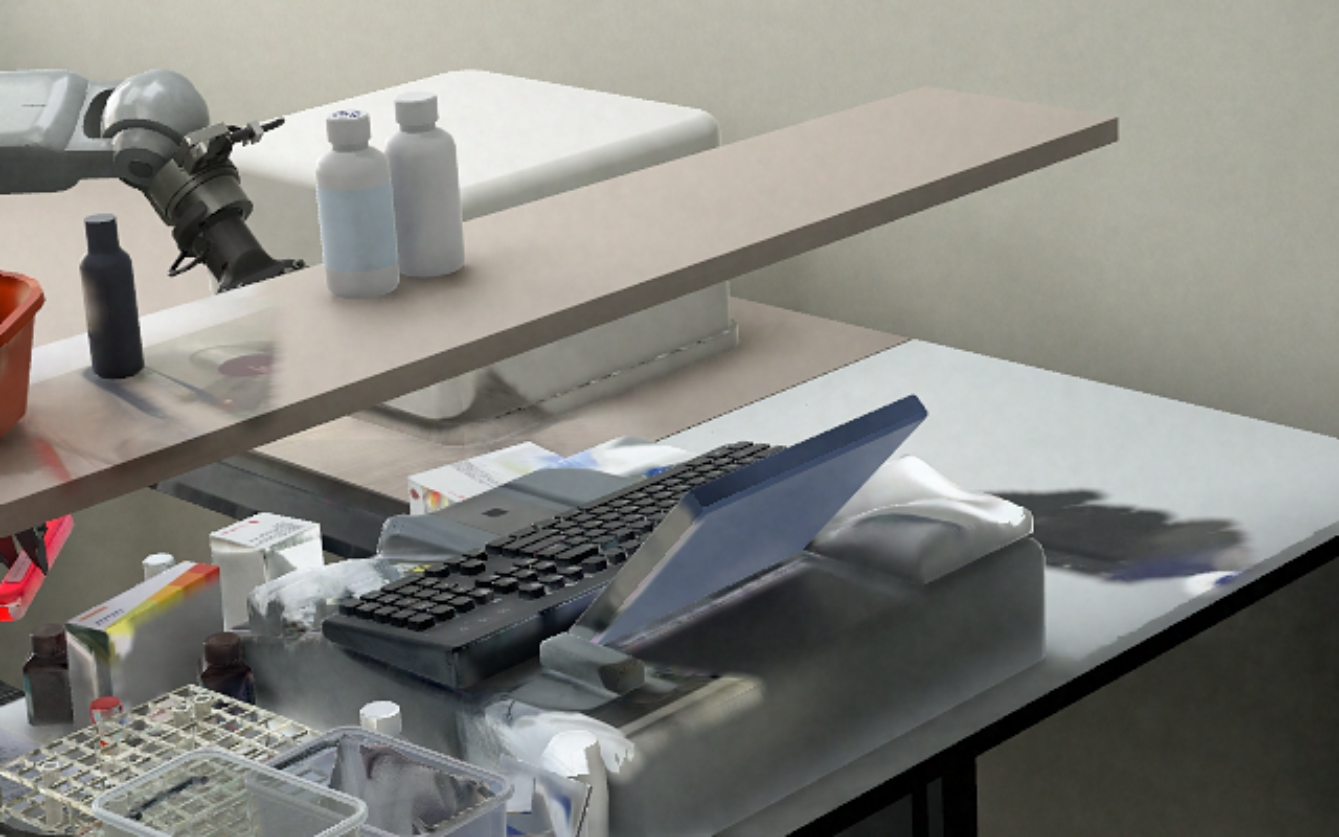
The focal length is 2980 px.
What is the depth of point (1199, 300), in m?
2.73
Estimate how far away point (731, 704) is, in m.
2.01
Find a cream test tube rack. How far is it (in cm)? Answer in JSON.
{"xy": [84, 812], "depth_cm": 200.4}
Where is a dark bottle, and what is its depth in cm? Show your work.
Location: (116, 268)
Edges: (99, 213), (119, 378)
Size in the image = sqrt((119 - 99)^2 + (378 - 213)^2) = 166 px
Actual size: about 9.6 cm
Depth = focal length * actual size / size in the image = 2980 * 9.6 / 166 = 172.3 cm
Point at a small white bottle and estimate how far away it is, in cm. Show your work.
Location: (354, 174)
Edges: (350, 144), (364, 298)
Size in the image = sqrt((364 - 350)^2 + (298 - 144)^2) = 155 px
Actual size: about 9.6 cm
Depth = focal length * actual size / size in the image = 2980 * 9.6 / 155 = 184.6 cm
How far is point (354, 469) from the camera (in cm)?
272.9
